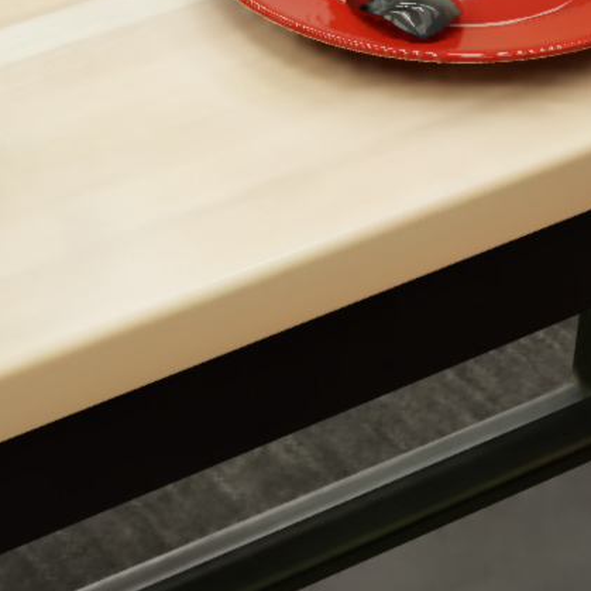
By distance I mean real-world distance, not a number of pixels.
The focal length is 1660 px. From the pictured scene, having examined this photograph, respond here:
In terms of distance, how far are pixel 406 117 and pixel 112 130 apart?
12.6 centimetres

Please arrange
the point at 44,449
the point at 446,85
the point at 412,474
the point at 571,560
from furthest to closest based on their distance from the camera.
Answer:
the point at 571,560 → the point at 412,474 → the point at 446,85 → the point at 44,449

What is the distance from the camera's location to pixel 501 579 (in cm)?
169.9

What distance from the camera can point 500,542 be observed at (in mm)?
1732

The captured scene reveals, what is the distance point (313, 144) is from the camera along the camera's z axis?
695 millimetres

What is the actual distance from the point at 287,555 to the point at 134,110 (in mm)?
693

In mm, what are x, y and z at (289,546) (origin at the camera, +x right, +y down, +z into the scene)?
(-5, 204, 1347)

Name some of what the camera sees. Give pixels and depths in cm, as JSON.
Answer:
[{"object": "black spoon", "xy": [416, 2], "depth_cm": 70.9}]

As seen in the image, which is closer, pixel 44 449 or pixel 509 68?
pixel 44 449

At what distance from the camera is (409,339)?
73.1 centimetres

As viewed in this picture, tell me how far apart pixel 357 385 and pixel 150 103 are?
154 millimetres

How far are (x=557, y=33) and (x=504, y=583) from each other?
1.07 m

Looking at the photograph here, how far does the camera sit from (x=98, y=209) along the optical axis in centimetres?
67.0

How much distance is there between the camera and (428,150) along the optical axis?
69.0 centimetres

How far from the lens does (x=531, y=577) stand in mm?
1699

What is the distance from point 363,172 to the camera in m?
0.68

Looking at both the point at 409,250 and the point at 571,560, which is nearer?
the point at 409,250

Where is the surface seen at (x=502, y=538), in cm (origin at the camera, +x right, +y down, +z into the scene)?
(21.6, 25.2, 173.6)
